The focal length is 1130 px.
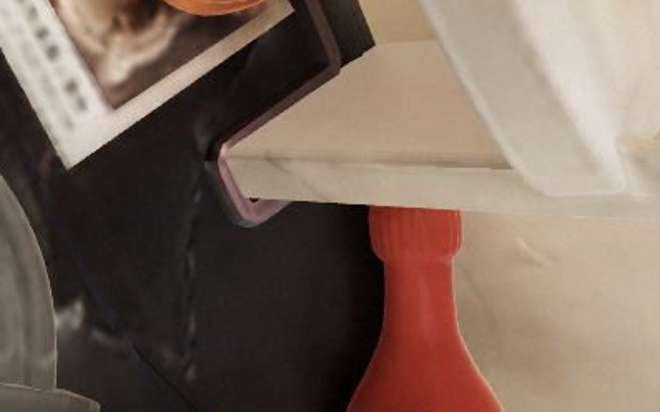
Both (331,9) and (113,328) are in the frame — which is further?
(331,9)

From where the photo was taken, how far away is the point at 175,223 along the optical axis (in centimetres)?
18.6

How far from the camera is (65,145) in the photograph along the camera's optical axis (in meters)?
0.17

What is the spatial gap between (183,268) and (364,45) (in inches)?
2.20

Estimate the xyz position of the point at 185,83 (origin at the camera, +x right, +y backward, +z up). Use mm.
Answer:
(-24, -184, 20)

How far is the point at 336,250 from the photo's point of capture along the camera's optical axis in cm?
21.0

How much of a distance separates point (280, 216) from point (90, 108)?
43 mm

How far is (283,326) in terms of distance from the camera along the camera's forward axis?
0.665ft

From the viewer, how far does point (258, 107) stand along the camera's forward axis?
0.634 feet

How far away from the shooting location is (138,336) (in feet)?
0.60

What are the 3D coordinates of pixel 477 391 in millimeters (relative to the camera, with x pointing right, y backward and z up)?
(25, -193, -32)

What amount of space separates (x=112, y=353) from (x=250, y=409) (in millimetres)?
33

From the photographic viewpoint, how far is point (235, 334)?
0.640ft

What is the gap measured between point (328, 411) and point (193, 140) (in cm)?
5.9

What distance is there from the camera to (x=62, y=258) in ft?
0.55

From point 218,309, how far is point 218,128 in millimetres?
31

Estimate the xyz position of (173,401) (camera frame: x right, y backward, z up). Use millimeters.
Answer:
(-26, -187, -32)

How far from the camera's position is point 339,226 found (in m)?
0.21

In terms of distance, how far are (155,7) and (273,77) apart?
2.7 centimetres
